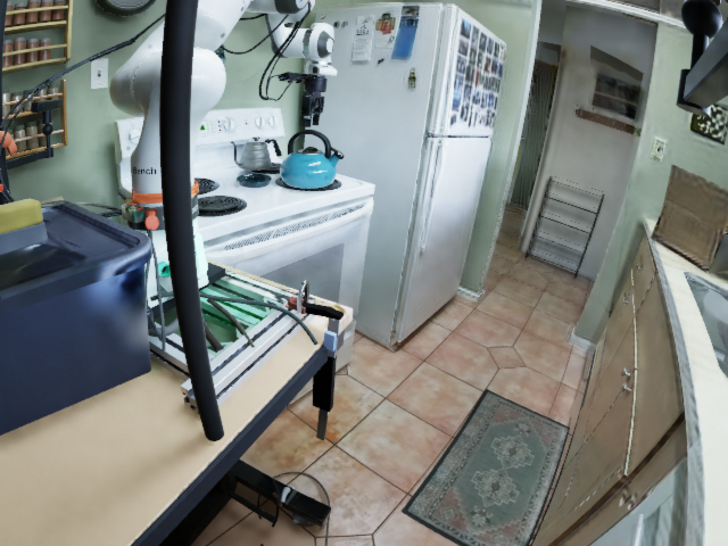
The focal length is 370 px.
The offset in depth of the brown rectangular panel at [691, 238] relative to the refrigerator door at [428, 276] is -81 centimeters.
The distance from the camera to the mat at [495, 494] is 117 centimeters.
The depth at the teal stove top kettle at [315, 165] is 116 centimeters.
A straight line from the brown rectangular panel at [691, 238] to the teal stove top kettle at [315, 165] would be 144 centimeters long.
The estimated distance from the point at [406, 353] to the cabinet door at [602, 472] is 127 centimeters.
